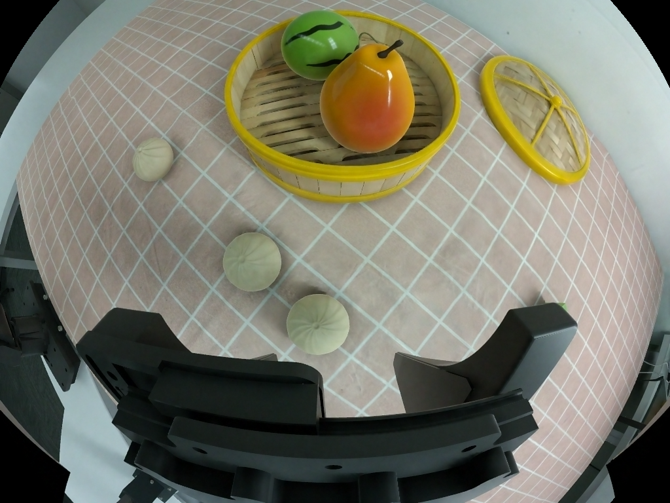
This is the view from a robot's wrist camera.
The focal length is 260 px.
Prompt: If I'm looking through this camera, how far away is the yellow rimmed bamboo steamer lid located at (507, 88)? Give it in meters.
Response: 0.239m

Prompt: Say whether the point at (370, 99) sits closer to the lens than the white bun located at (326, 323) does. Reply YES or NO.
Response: YES

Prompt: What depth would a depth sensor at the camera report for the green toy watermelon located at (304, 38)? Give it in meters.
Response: 0.163m

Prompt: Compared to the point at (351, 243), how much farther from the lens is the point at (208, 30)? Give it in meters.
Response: 0.036m

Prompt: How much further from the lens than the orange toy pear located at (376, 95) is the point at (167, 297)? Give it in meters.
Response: 0.080m

